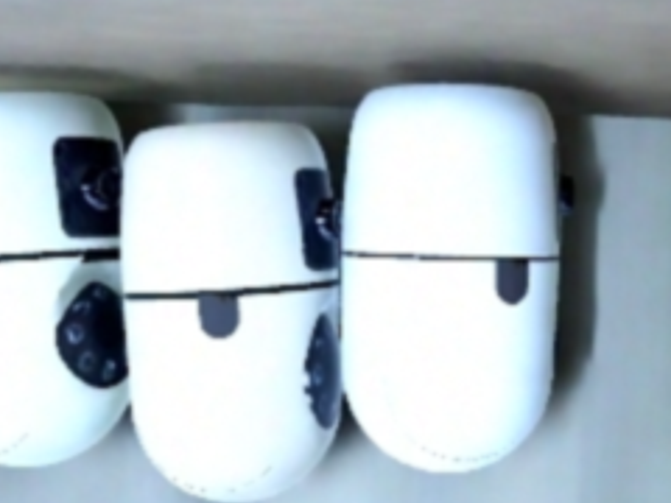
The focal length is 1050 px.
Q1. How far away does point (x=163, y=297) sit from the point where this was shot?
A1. 31.6 centimetres.

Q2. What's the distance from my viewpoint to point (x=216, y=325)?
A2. 31.1 centimetres.

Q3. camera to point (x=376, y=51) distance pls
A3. 31.7 centimetres.

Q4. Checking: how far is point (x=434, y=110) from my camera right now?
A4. 30.3 centimetres.

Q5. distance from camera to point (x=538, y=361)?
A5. 31.2 centimetres.

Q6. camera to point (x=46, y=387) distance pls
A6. 32.6 centimetres.

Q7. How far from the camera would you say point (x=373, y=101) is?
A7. 31.8 centimetres.

